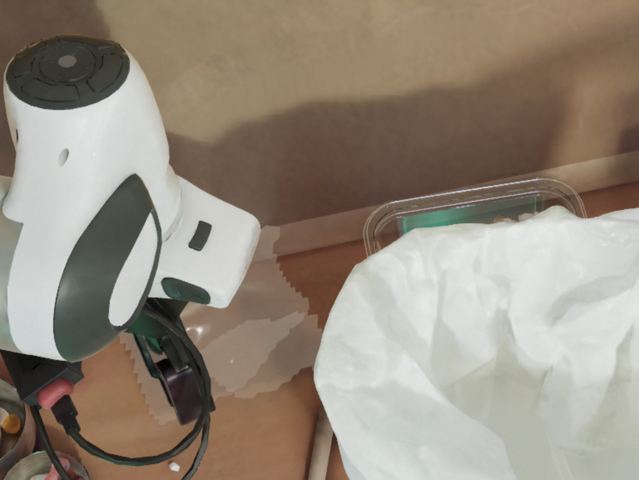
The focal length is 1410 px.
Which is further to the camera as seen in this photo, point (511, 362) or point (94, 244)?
point (511, 362)

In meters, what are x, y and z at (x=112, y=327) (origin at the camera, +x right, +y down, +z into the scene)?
(-0.115, 0.048, 0.786)

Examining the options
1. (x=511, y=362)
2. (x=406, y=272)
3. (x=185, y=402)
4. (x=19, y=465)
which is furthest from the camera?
(x=19, y=465)

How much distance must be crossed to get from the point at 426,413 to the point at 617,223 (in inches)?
6.05

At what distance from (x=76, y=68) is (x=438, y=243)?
22.5 cm

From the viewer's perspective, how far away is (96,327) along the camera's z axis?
774mm

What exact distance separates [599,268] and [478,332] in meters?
0.08

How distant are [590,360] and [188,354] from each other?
0.827 feet

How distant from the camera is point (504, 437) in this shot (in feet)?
3.10

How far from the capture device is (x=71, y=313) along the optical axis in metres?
0.76

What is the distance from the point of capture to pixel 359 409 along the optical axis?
751 millimetres

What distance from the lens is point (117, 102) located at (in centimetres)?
77.8

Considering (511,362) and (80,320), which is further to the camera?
(511,362)

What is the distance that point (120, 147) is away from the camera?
790 millimetres

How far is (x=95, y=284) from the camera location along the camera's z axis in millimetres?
761

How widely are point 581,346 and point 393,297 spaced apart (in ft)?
0.38

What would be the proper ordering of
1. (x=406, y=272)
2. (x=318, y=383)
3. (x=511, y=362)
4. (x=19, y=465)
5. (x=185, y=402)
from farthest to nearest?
(x=19, y=465) > (x=185, y=402) > (x=511, y=362) > (x=406, y=272) > (x=318, y=383)

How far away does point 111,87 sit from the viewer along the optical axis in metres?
0.78

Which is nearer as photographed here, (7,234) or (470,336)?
(7,234)

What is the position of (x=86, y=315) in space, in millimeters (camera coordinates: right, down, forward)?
(-126, 41, 764)

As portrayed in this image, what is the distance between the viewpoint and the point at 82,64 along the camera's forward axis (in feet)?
2.59

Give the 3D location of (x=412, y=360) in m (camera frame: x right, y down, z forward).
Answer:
(0.051, 0.066, 0.771)

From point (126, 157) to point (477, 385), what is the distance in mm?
256
